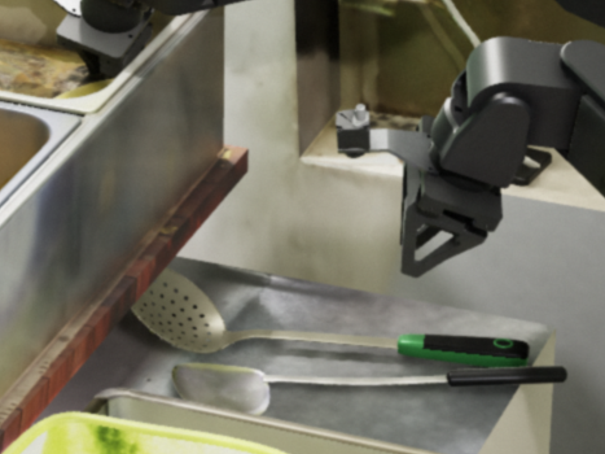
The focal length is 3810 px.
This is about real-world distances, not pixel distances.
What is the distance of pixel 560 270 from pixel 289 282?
0.537 metres

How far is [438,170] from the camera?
2.901 metres

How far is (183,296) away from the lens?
3506 millimetres

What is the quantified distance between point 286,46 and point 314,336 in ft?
2.081

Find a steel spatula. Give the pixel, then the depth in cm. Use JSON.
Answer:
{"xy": [224, 384], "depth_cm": 340.3}

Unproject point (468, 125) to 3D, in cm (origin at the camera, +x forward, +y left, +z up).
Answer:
(285.2, -12.4, 7.6)

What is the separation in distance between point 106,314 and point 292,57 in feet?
2.602

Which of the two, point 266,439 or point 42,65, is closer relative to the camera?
point 266,439

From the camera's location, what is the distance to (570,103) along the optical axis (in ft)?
9.342

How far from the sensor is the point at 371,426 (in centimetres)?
334.9

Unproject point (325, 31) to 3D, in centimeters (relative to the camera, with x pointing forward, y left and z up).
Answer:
(410.8, -2.5, 21.0)

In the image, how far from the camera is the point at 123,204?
333.0 centimetres

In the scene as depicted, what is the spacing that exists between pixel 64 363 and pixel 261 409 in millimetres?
228

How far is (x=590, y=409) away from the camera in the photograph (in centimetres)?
409.8

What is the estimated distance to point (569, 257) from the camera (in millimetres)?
4023

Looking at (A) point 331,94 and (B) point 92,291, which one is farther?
(A) point 331,94

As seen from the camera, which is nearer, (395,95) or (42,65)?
(42,65)

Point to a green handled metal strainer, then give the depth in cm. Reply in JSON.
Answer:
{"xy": [407, 345], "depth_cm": 344.0}

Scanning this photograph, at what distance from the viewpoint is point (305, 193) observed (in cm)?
409.6
